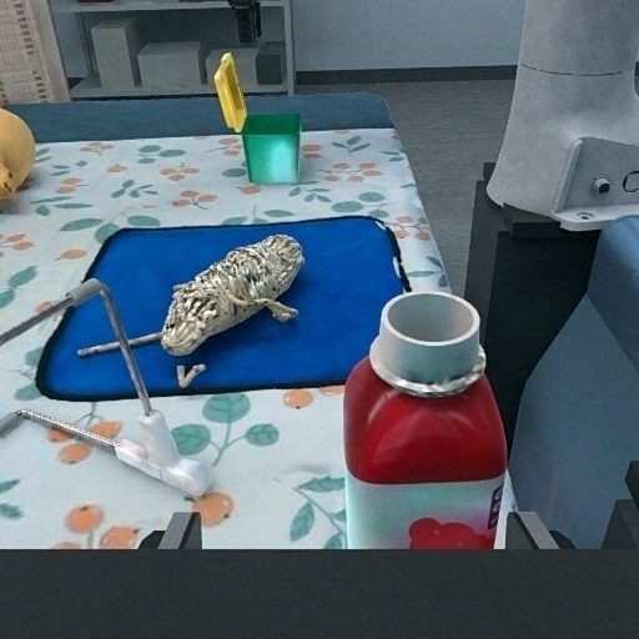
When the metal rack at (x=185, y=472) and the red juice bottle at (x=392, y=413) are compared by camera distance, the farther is the metal rack.
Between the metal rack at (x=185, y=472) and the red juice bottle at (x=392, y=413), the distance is 8 inches.
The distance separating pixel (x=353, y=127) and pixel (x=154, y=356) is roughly 23 inches.
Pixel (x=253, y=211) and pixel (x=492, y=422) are 22 inches apart.
